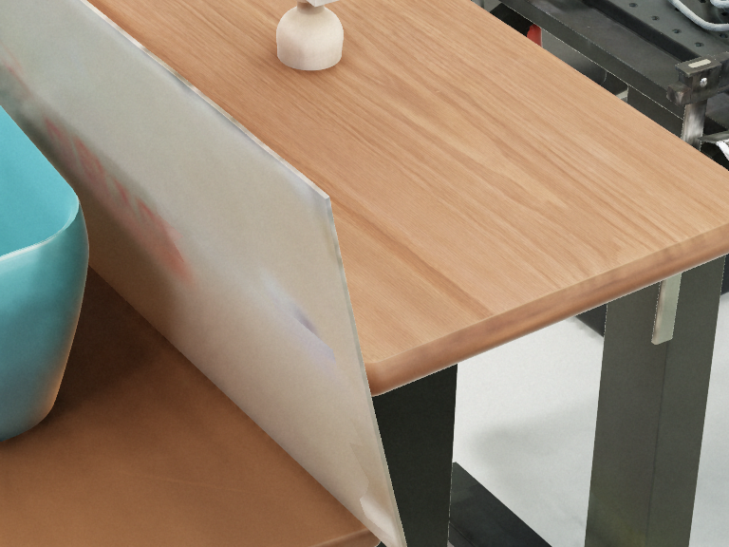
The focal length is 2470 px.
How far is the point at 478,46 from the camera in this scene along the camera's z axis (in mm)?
1807

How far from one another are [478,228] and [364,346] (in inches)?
6.02

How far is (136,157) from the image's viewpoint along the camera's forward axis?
5.142 ft

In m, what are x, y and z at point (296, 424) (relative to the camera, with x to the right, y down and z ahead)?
(-0.043, 0.096, 1.572)

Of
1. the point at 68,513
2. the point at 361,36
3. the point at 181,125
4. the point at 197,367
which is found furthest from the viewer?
the point at 361,36

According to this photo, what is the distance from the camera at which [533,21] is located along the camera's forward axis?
6.446ft

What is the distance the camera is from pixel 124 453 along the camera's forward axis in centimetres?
162.3

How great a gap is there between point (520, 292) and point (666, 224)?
0.130 meters

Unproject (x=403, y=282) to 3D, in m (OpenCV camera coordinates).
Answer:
(0.025, 0.006, 1.551)

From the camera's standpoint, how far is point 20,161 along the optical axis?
1.641 meters

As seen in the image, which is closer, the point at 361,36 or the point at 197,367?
the point at 197,367

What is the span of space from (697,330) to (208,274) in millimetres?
661

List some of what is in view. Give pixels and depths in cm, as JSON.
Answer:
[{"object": "light wood goblet", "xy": [312, 47], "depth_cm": 175.5}]

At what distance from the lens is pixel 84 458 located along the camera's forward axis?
5.308ft

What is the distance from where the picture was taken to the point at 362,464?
150.3cm

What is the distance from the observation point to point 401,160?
167.2cm

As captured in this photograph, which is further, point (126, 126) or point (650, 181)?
point (650, 181)

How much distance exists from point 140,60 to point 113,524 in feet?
0.990
